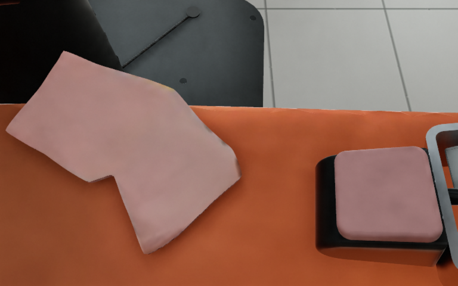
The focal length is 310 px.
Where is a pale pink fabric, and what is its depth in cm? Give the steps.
Pixel: (68, 111)
Edge pixels: (91, 182), (174, 89)
Size in pixels = sqrt((174 - 91)^2 + (182 - 89)^2) = 125 px
True size: about 4.8 cm
Distance = focal length * true size / size in pixels = 310 * 4.8 / 125 = 11.9 cm
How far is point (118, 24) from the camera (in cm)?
61.1
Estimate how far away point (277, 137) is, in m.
0.125
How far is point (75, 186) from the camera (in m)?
0.116
